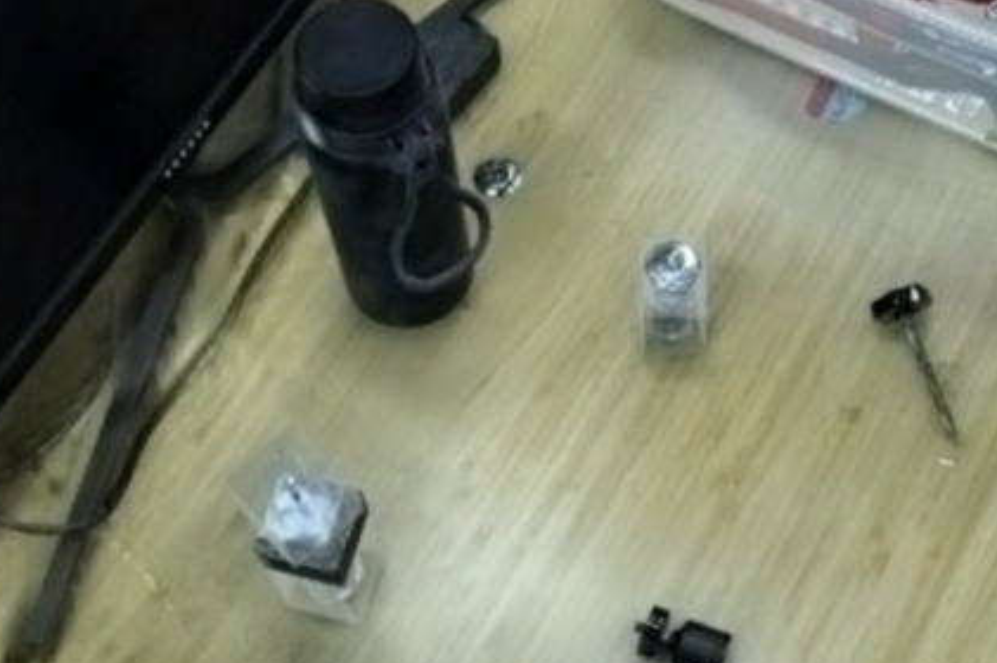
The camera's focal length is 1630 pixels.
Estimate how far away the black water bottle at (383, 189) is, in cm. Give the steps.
Actual span ≈ 7.9 cm
Opposite edges: (322, 209), (456, 167)
Span in pixels = √((456 − 322)² + (209 − 167)²) = 140 px
Distance = focal length × actual span ÷ span in pixels = 1630 × 7.9 ÷ 140 = 92.0 cm
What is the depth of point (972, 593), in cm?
91.0
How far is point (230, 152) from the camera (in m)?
1.082
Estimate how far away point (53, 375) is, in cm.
101.9
